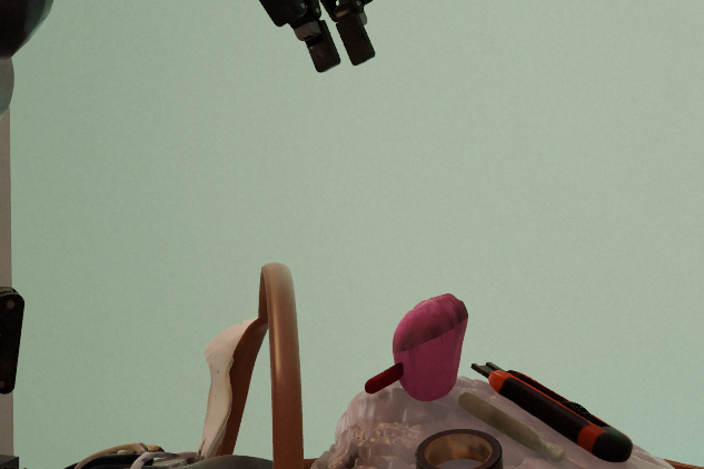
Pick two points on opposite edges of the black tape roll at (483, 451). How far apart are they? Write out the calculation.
Physical size ≈ 5.4 cm
Opposite edges: (415, 464), (502, 464)
Apparent size = 502 - 415 = 87 px
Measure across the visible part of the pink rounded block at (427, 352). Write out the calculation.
Physical size ≈ 7.1 cm
Opposite edges: (406, 391), (457, 299)
Apparent size = sqrt((457 - 406)^2 + (391 - 299)^2) = 105 px
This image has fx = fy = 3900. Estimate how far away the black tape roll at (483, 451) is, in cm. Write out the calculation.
Distance = focal length * physical size / apparent size = 3900 * 5.4 / 87 = 242.1 cm
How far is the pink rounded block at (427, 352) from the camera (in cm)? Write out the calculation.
Distance = focal length * physical size / apparent size = 3900 * 7.1 / 105 = 263.7 cm
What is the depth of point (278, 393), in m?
2.10
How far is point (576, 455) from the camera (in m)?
2.48
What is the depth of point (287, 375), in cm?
211.3
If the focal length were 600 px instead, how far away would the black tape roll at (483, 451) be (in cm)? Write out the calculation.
Distance = focal length * physical size / apparent size = 600 * 5.4 / 87 = 37.2 cm
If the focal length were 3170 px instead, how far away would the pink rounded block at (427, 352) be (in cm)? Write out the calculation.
Distance = focal length * physical size / apparent size = 3170 * 7.1 / 105 = 214.4 cm
